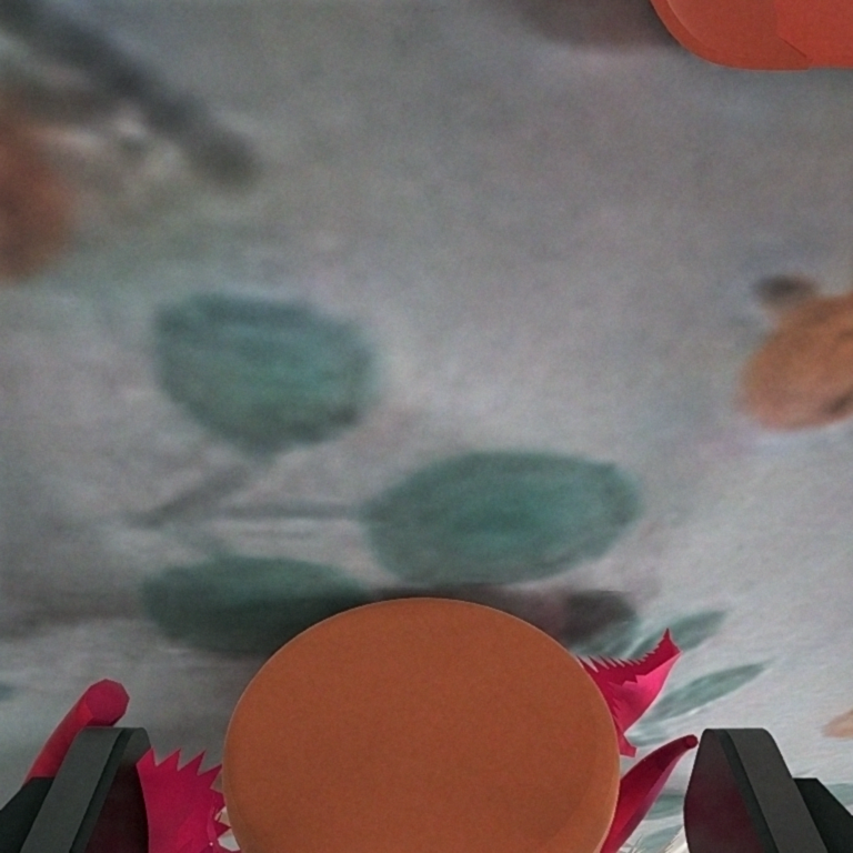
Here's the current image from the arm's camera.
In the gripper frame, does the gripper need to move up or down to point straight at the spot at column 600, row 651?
down
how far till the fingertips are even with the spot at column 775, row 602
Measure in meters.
0.030 meters
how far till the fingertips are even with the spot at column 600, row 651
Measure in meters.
0.031 meters
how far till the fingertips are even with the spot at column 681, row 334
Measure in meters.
0.009 meters
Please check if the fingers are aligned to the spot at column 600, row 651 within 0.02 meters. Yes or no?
no
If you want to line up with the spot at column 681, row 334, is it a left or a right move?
right
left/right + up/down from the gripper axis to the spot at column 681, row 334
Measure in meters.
0.027 meters to the right, 0.057 meters up
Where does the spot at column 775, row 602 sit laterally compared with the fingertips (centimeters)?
5.8 centimeters to the right
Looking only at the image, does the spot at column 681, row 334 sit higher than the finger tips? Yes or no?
yes
